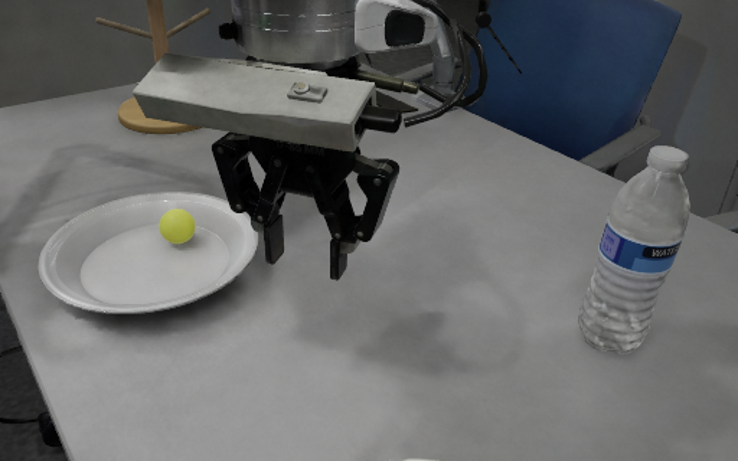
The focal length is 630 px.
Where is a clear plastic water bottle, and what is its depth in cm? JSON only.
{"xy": [643, 212], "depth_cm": 51.3}
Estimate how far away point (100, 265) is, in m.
0.68
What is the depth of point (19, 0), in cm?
147.1
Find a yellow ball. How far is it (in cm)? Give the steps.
Pixel: (176, 219)
Edges: (158, 226), (195, 226)
Apparent size = 195 - 158 = 37 px
True size ≈ 4.0 cm
Distance = focal length * true size / apparent size = 630 * 4.0 / 37 = 68.1 cm
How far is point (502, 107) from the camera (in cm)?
153.2
